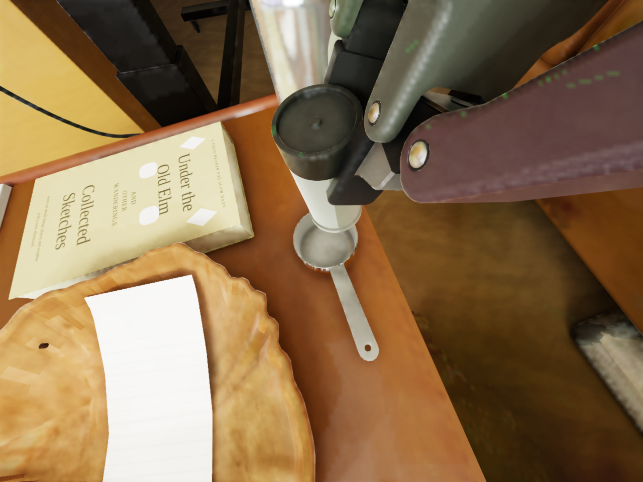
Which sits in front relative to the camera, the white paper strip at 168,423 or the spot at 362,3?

The spot at 362,3 is nearer the lens.

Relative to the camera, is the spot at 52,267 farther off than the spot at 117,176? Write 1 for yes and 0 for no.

0

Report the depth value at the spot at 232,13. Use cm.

Roughly 82.8 cm from the viewpoint.

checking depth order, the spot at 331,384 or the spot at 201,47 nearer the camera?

the spot at 331,384

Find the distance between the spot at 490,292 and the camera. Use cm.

Looks like 60.0 cm.

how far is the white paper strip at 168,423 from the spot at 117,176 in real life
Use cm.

Estimated: 23.2 cm.

